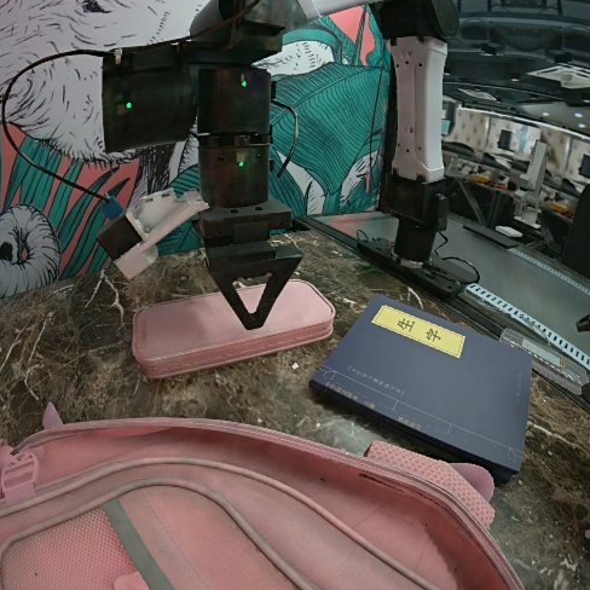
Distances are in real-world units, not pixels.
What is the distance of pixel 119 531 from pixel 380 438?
7.23 inches

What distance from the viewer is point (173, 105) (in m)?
0.14

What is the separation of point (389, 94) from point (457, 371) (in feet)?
2.35

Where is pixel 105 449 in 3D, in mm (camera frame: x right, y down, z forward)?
(-126, 101, 146)

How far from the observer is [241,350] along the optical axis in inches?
10.12

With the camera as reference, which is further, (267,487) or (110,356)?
(110,356)

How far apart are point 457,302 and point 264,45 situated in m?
0.39

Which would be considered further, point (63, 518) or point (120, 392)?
point (120, 392)

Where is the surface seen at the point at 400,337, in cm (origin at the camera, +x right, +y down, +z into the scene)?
(9.8, 4.0, 25.7)

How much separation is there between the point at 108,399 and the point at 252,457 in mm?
143

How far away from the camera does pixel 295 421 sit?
0.687 ft

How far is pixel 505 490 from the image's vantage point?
0.469 ft

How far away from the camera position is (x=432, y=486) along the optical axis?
0.396ft

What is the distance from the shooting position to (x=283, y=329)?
0.27 metres

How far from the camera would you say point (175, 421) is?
14.9cm

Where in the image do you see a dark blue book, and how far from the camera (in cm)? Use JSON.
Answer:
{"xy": [432, 446], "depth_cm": 17.9}

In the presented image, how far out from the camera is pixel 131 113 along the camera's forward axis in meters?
0.13
